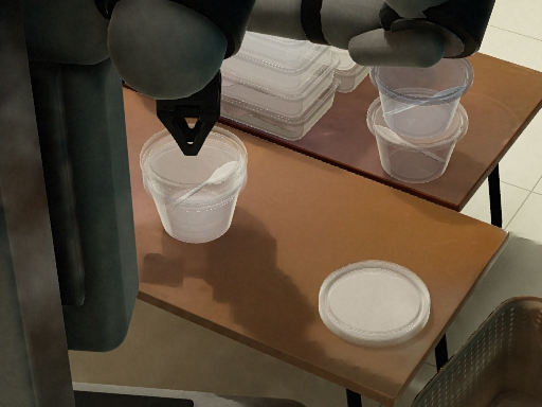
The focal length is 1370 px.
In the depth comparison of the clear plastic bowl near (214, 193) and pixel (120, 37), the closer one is pixel (120, 37).
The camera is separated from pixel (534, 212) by 2.0 metres.
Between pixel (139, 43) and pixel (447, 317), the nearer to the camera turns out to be pixel (139, 43).
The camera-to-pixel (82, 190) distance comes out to 1.0 metres.
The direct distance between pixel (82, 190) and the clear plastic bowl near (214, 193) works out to 0.5 metres.
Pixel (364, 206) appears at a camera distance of 1.6 metres.
